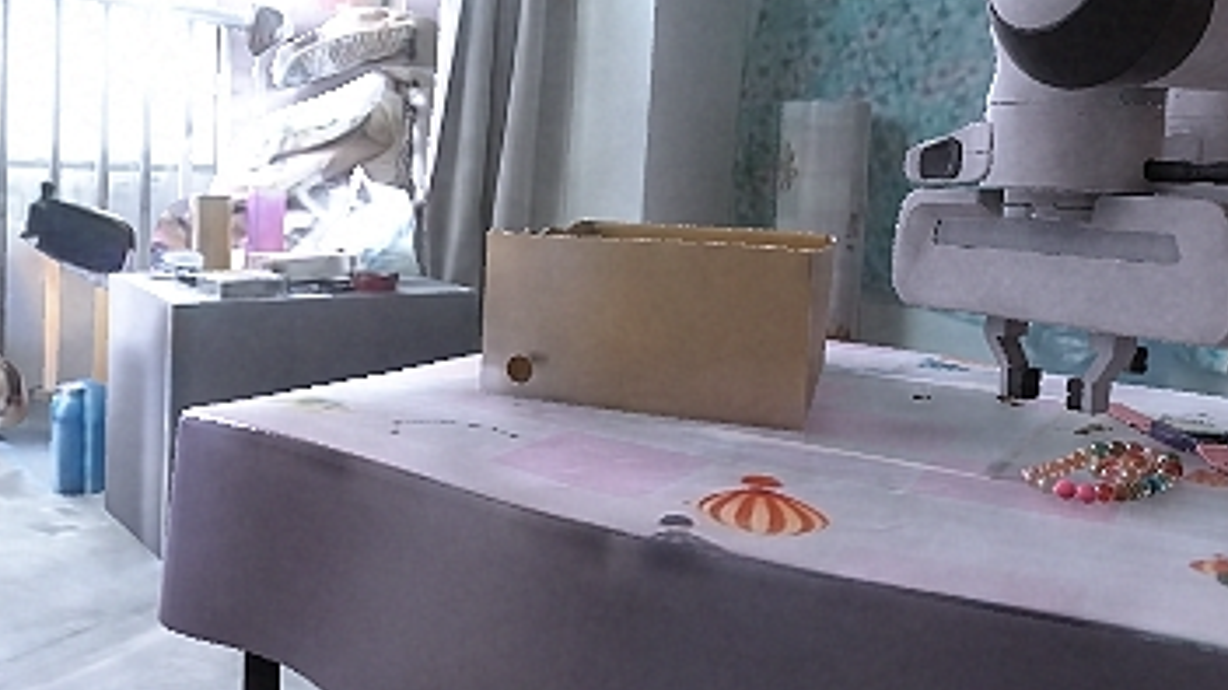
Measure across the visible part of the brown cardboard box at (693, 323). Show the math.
Actual size ≈ 24.9 cm
Endpoints: (483, 309), (825, 333)
Apparent size = √((825 − 483)² + (333 − 309)²) = 343 px
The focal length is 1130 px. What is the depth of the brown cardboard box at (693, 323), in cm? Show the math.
Distance = focal length × actual size / apparent size = 1130 × 24.9 / 343 = 82.0 cm
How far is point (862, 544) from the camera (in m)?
0.526
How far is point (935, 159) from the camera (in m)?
0.669
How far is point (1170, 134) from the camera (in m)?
0.705
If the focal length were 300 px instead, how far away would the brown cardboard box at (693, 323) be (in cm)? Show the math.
Distance = focal length × actual size / apparent size = 300 × 24.9 / 343 = 21.8 cm
